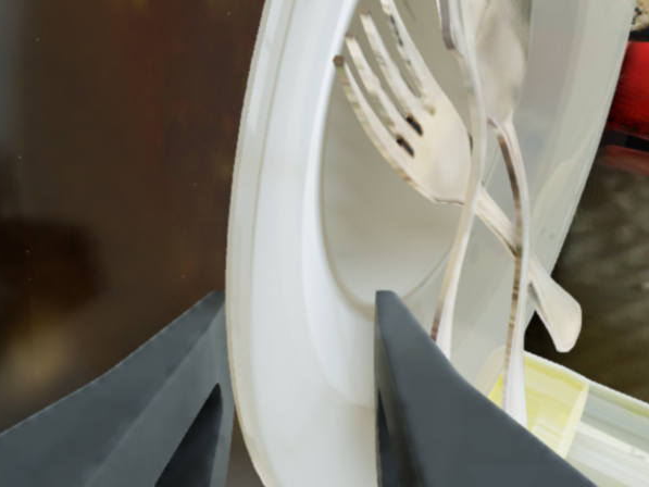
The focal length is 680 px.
Nearer to camera: the steel fork at (423,154), or the spot at pixel (57,374)? -> the spot at pixel (57,374)
Nearer to camera: the spot at pixel (83,204), or the spot at pixel (461,398)? -> the spot at pixel (461,398)
Nearer to camera: the spot at pixel (425,70), or the spot at pixel (161,187)? -> the spot at pixel (161,187)
How far is the spot at pixel (26,338) from me, looking through this camera? A rough figure will do. -> 0.10 m
the depth at the spot at pixel (37,200)? A rough figure will do. -> 0.09 m
How far from the spot at pixel (461,398) is the spot at pixel (161,187)? A rough figure will do. -> 0.06 m
